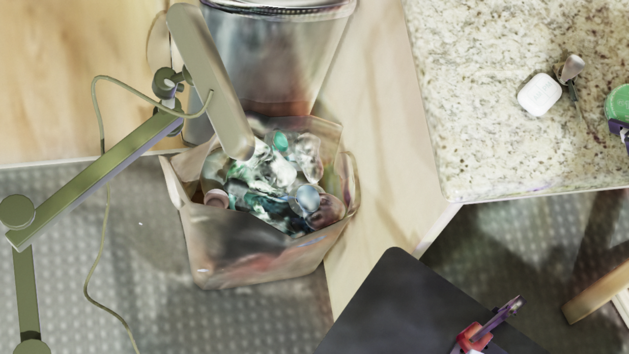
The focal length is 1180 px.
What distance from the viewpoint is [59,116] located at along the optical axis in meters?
2.503

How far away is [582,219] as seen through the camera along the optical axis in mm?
2612

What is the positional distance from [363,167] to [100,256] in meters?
0.737

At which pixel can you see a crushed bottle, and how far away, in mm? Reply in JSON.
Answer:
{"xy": [313, 195], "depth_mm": 2143}

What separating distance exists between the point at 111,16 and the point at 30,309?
5.028 ft

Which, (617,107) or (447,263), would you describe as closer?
(617,107)

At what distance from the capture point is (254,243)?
2177mm

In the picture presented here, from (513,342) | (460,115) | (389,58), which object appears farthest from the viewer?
(389,58)

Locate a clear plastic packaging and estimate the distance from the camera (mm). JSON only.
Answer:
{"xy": [309, 153], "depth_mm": 2232}

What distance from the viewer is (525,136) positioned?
156.3cm

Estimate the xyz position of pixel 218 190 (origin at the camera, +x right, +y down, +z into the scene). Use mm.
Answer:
(-178, 25, 2179)

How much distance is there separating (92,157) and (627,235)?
3.886ft

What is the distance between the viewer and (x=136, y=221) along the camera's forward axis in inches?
96.31

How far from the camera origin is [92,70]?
2.554 m

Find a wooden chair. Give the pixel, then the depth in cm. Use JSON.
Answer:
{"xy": [598, 294], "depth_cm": 234.9}

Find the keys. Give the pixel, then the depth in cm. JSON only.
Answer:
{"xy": [566, 66], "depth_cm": 158.6}

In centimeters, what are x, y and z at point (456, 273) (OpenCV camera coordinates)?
(30.5, 20.7, 251.8)

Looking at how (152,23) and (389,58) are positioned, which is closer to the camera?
(389,58)

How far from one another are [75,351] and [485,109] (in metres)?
1.124

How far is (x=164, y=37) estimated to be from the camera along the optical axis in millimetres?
2567

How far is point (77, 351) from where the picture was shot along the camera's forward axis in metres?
2.332
